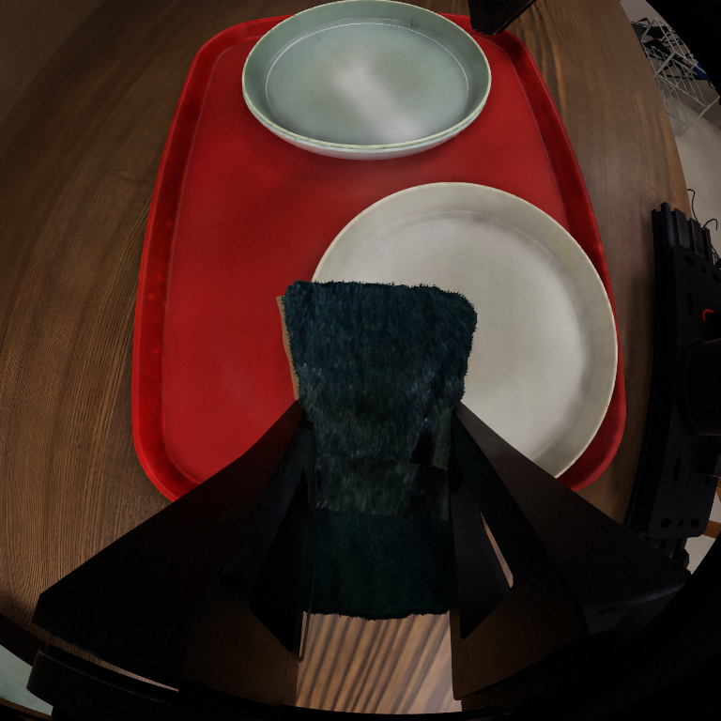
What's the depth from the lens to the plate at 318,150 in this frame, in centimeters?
20.8 centimeters

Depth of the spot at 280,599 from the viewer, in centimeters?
7.1 centimeters

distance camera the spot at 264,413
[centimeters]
20.5 centimeters

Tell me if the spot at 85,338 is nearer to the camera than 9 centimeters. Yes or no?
No

